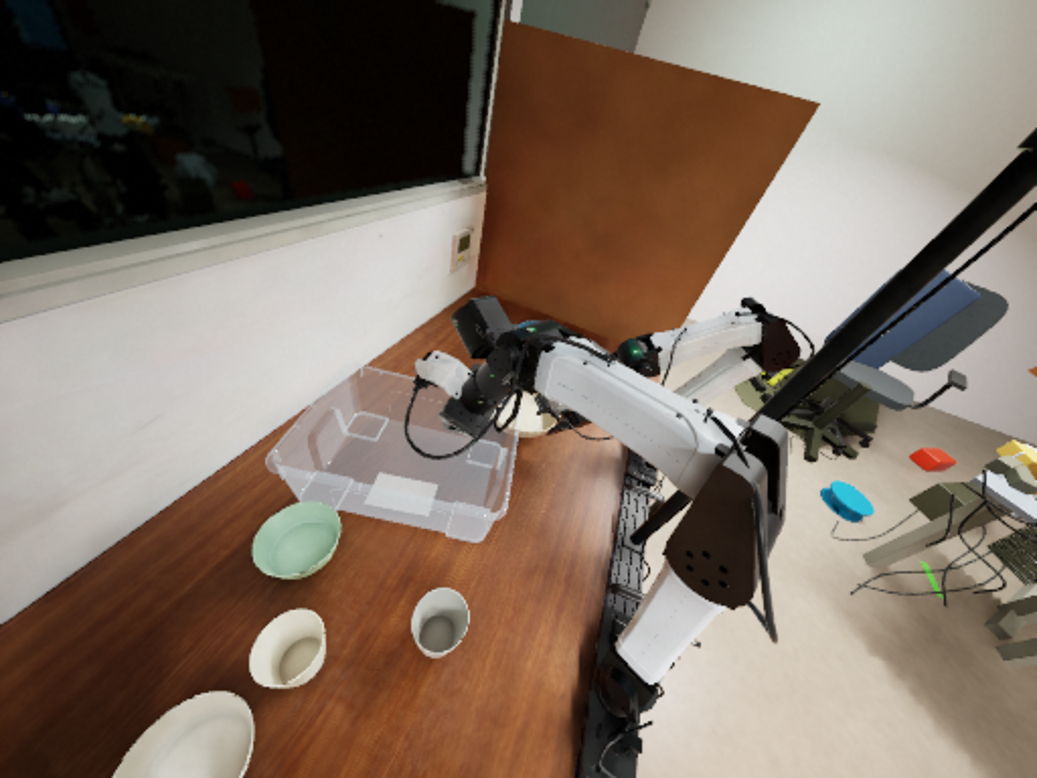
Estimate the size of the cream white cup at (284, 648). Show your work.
Actual span ≈ 8.6 cm
Edge pixels: (251, 648), (326, 648)
Span in the image = 326 − 251 = 75 px
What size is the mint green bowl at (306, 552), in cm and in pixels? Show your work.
Actual span ≈ 12.3 cm
Edge pixels: (295, 504), (295, 578)
Span in the image = 578 − 504 = 74 px
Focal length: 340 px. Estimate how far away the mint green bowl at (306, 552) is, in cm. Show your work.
Depth = focal length × actual span / span in the image = 340 × 12.3 / 74 = 56.5 cm
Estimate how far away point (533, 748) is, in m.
0.449
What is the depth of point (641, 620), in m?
0.368
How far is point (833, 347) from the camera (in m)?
0.366
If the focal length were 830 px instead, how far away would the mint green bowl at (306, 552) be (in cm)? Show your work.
Depth = focal length × actual span / span in the image = 830 × 12.3 / 74 = 138.0 cm
